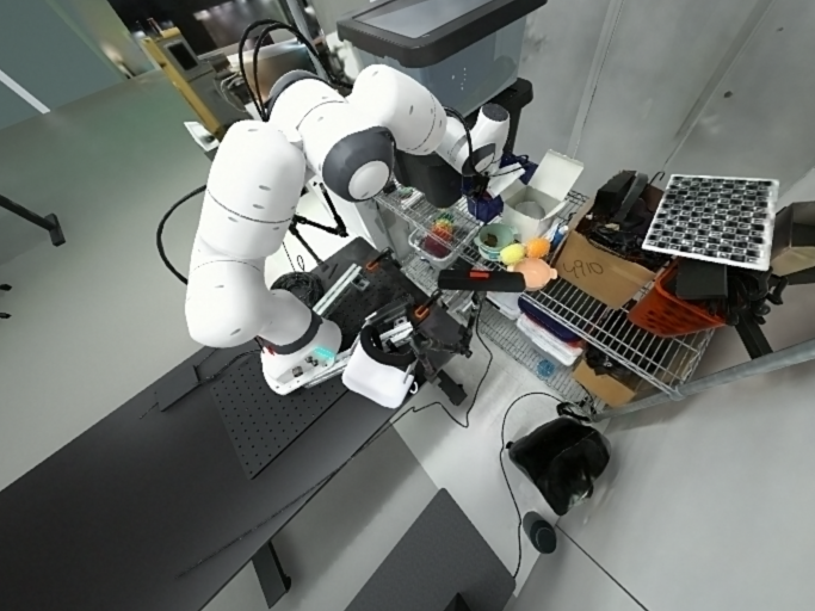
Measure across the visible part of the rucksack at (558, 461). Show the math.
Actual size ≈ 29.4 cm
Edges: (533, 484), (596, 430)
Size in the image = √((596 - 533)² + (484 - 430)²) = 83 px
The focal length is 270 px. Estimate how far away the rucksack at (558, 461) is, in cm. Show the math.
Depth = focal length · actual size / size in the image = 270 · 29.4 / 83 = 95.6 cm
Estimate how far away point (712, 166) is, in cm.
123.4
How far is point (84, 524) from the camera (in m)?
0.659
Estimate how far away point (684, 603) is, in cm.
46.1
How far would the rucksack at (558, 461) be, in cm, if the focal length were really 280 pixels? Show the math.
Depth = focal length · actual size / size in the image = 280 · 29.4 / 83 = 99.2 cm
